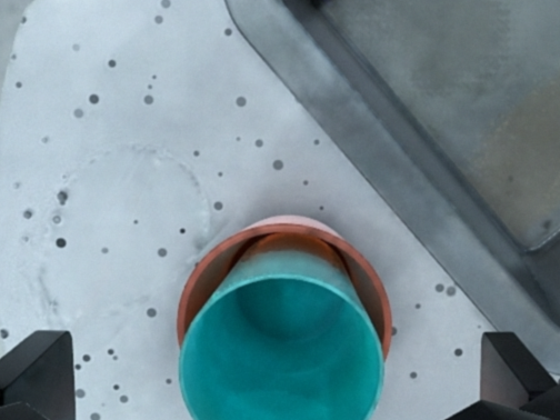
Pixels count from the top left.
**Question:** The teal cup near x=251, y=352 is less than 30 centimeters from camera, true? True or false?
**Answer:** True

**Question:** Estimate how far the teal cup near x=251, y=352 lies from the spot at pixel x=2, y=393 in the physical scene. [centimeters]
**Answer:** ~11.3 centimeters

**Question:** Is the spot at pixel x=431, y=205 less than 11 centimeters from the camera? True or false?
**Answer:** False

**Question:** Work out how far the spot at pixel x=512, y=229 is from the camera's viewpoint. [centimeters]
**Answer:** It's 31.6 centimeters away.

**Question:** Could you estimate how far the spot at pixel x=339, y=55 is from the camera in centimeters?
**Answer:** It's roughly 26.6 centimeters from the lens.

**Question:** Judge whether the spot at pixel x=43, y=351 lies more than 6.4 centimeters away from the camera. True or false?
**Answer:** True

**Question:** Looking at this photo, is the spot at pixel x=298, y=332 farther from the camera than the spot at pixel x=2, y=393? True or false?
**Answer:** True

**Question:** Estimate depth: the spot at pixel x=468, y=78. [centimeters]
**Answer:** I'd estimate 30.4 centimeters.

